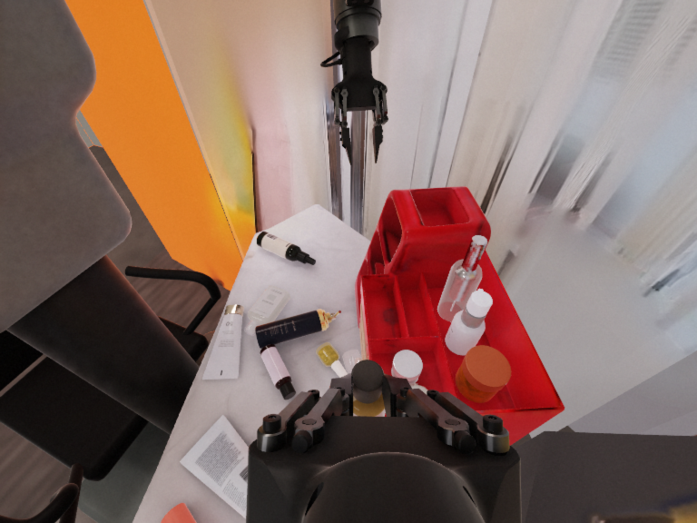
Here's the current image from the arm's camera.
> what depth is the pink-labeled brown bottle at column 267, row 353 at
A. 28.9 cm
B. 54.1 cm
B
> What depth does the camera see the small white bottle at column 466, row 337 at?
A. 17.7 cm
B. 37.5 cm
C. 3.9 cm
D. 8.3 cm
B
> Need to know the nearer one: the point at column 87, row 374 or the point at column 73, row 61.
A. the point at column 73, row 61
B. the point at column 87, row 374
A
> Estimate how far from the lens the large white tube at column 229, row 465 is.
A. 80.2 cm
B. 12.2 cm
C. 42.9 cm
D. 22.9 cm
C
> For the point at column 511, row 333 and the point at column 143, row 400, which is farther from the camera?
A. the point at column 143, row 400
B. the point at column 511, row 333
A
